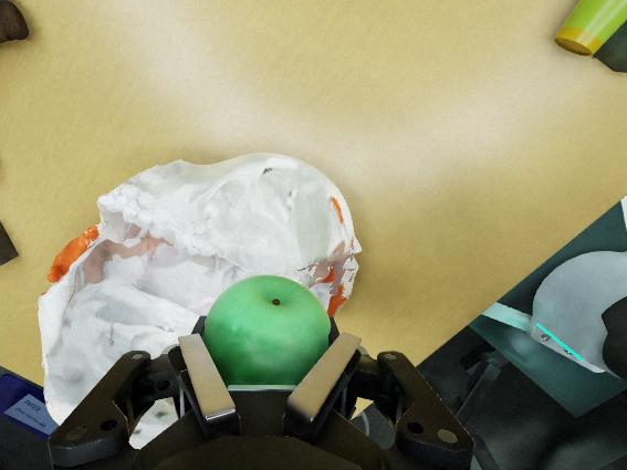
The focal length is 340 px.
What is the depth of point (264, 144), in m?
0.36
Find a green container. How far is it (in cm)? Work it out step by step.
Position in the image: (594, 4)
Edges: (580, 0), (619, 26)
Size in pixels = √((619 − 580)² + (26 − 0)²) = 47 px
Real size ≈ 3.7 cm
Distance from the camera = focal length × real size ÷ size in pixels = 340 × 3.7 ÷ 47 = 26.8 cm
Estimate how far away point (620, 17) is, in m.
0.27
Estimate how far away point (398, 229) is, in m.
0.39
